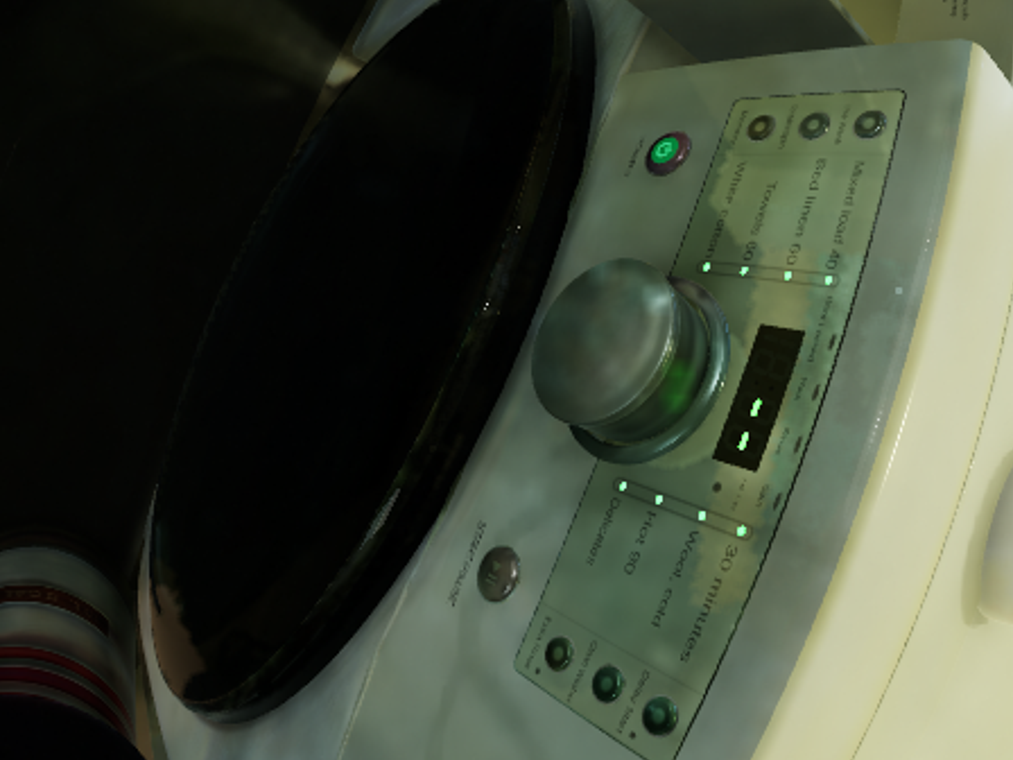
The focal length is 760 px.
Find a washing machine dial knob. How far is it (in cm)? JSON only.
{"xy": [609, 331], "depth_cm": 20.5}
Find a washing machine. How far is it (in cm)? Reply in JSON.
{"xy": [457, 218], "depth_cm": 30.1}
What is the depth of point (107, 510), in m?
1.01
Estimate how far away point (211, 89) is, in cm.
100.6
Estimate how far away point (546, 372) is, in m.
0.22
